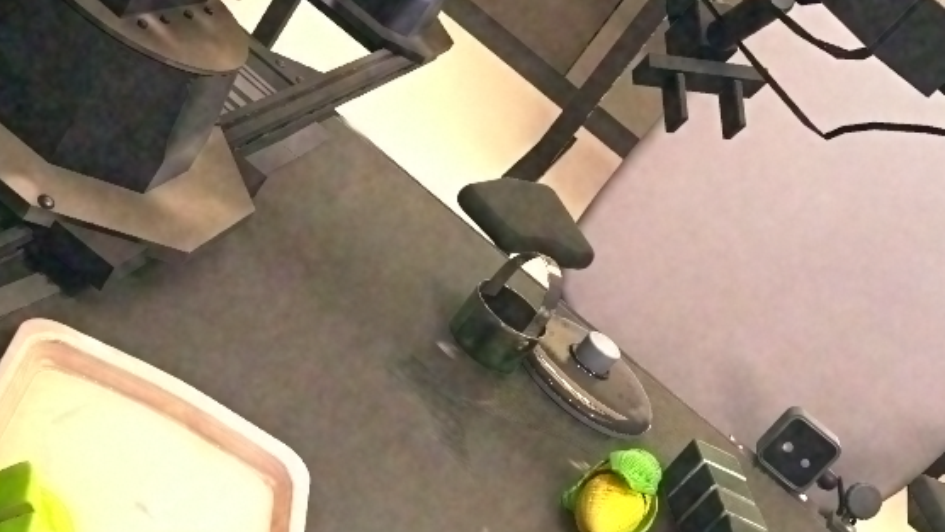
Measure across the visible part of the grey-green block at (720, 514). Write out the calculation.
Physical size ≈ 4.9 cm
Edge pixels: (679, 524), (757, 506)
Apparent size = √((757 - 679)² + (524 - 506)²) = 80 px
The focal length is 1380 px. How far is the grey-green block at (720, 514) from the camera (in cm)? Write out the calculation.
Depth = focal length · physical size / apparent size = 1380 · 4.9 / 80 = 84.5 cm
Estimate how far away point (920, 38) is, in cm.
53.2
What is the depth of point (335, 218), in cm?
88.9
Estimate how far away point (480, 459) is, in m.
0.779
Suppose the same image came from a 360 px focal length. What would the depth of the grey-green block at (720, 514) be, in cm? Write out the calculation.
Depth = focal length · physical size / apparent size = 360 · 4.9 / 80 = 22.1 cm
